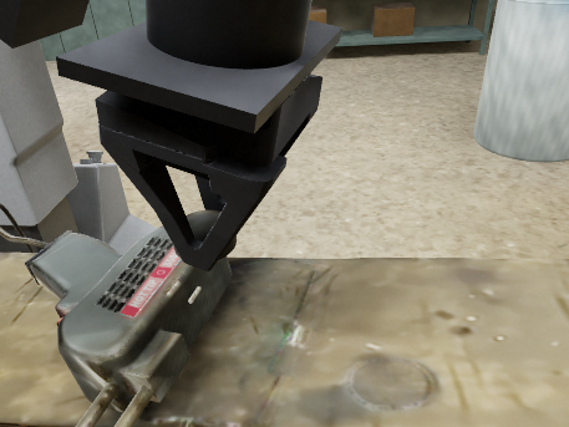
Input: Please compute the straight-line distance between the grey soldering gun at x=161, y=295 and the soldering gun cord at x=30, y=243. Report lengths in cm. Answer in JSON.
Output: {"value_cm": 17.8}
Input: Please verify whether the lens is less than 30 centimeters from the soldering gun cord at x=30, y=243. Answer in JSON.
Output: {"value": false}
Input: the depth at the grey soldering gun at x=161, y=295 in cm? Answer in JSON.
Output: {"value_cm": 24.6}
Input: What's the distance to the point at x=461, y=356 from the camera position in cm? Answer in JSON.
Output: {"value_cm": 27.2}
Input: distance from camera to the point at x=188, y=76 in cm? Answer in JSON.
Output: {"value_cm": 13.6}
Input: I want to know how far the point at x=4, y=150 is from the camera. Report lengths in cm. Answer in JSON.
Output: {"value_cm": 67.4}
Input: The point at x=4, y=150 and the point at x=300, y=418: distance in cm? Answer in JSON.
Output: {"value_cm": 64.5}
Input: is the point at x=219, y=238 further away than 8.3 centimeters from cam
Answer in JSON.
Output: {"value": true}
